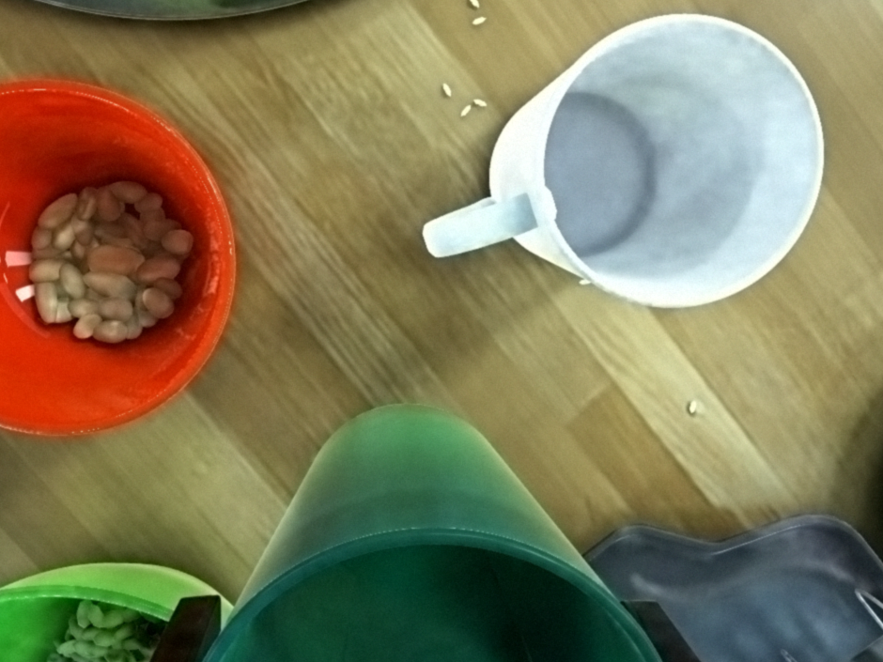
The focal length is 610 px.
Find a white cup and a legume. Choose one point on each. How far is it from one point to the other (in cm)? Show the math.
White cup: at (627, 197), depth ≈ 23.4 cm
Legume: at (116, 283), depth ≈ 22.7 cm
Offset across the image ≈ 19.5 cm
Depth offset = 23.4 − 22.7 = 0.7 cm
Straight-line distance = √(offset across the image² + depth offset²) = √(19.5² + 0.7²) = 19.5 cm
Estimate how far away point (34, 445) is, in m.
0.243
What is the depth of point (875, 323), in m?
0.243
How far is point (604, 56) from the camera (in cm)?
17.0
